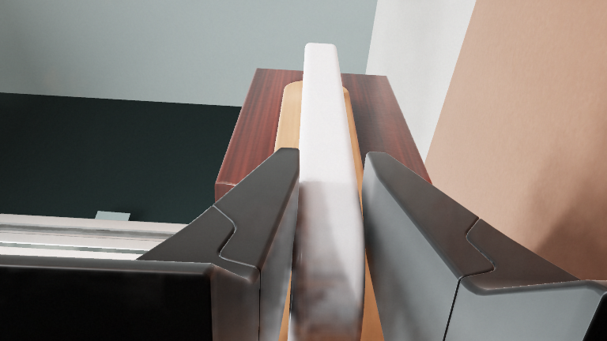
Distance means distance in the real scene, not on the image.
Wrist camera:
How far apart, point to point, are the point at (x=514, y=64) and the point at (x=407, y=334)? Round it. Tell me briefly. Close to 39 cm.
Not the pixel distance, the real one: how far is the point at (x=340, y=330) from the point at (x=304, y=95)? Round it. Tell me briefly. Roughly 9 cm.
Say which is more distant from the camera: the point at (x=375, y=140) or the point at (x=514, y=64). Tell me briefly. The point at (x=514, y=64) is farther.
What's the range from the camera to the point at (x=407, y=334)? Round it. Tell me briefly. I'd estimate 8 cm.
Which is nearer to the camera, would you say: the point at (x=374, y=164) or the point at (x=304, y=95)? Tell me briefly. The point at (x=374, y=164) sits closer.
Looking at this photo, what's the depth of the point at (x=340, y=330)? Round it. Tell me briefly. 10 cm.
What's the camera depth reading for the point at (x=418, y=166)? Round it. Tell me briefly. Around 21 cm.
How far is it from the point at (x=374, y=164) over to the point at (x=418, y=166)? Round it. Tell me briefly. Somewhere around 11 cm.
